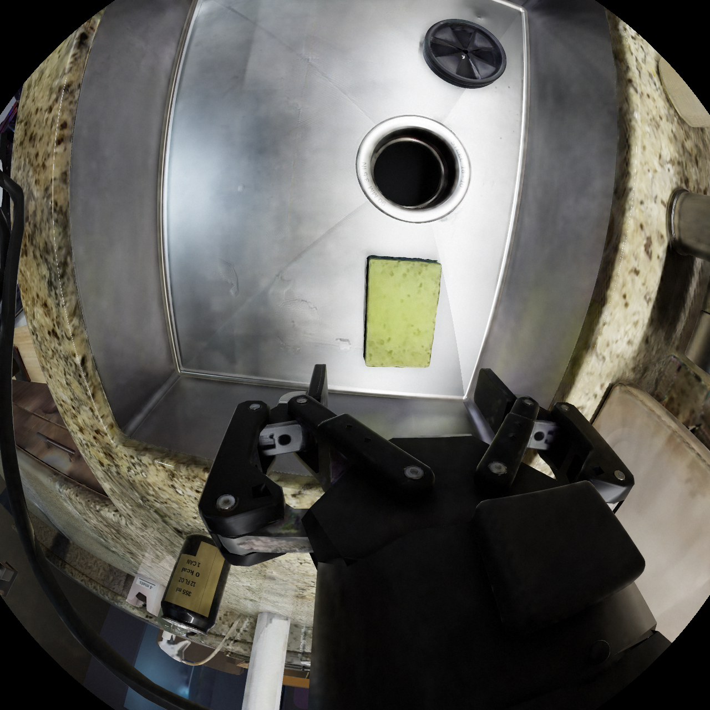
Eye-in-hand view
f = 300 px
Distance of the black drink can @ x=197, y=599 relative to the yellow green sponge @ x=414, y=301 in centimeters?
38.9 cm
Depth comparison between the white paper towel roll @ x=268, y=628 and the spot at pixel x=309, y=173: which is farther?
the white paper towel roll @ x=268, y=628
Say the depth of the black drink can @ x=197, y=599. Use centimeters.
20.0 cm
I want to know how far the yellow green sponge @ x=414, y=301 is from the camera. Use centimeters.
28.8 cm
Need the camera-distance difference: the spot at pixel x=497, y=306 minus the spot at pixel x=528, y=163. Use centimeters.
8.2 cm
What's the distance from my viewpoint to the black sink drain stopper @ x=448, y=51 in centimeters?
17.0 cm
